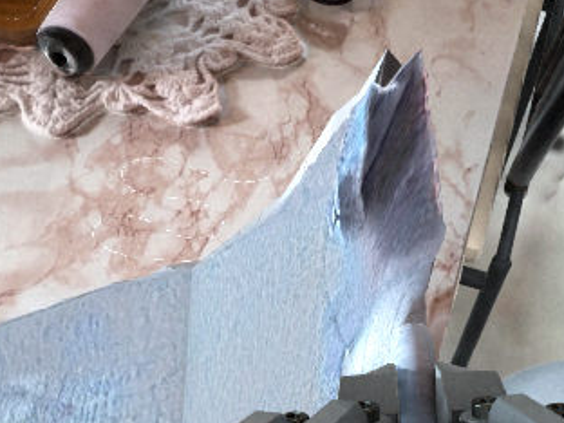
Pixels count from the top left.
Query: Is the pale pink thread spool at x=85, y=4 more in the foreground than the point at x=347, y=315? Return a boolean.
Result: false
Query: Which has the larger depth value, the point at x=91, y=378 or the point at x=205, y=2?
Result: the point at x=205, y=2
Query: Which object, the point at x=416, y=118 or the point at x=156, y=281, has more distance to the camera?
Result: the point at x=156, y=281
Query: Which would the camera see as farther away: the point at x=310, y=338 or the point at x=149, y=384?
Result: the point at x=149, y=384
